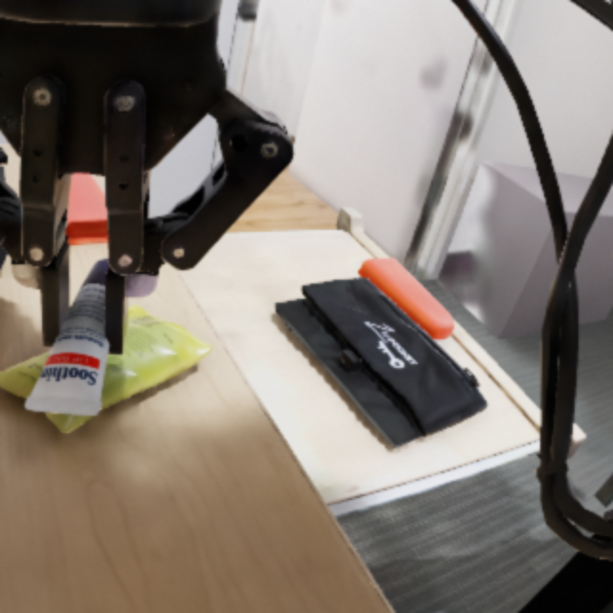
Q1. In this image, is point (464,464) over 20 cm away from the camera?
A1. Yes.

Q2. So how far away from us is the white tube at (81,370) in this picture? Give it in centimeters. Just the number.
A2. 19.6

Q3. Is the black pouch at (378,336) in excess of 24 cm from the lens?
A3. Yes.

Q4. Compare the depth of point (52,479) and point (150,33). Which is farther?
A4. point (52,479)

Q5. In this picture, how far from the camera is point (123,479)? Give it in centimeters. Just the number.
A5. 22.7

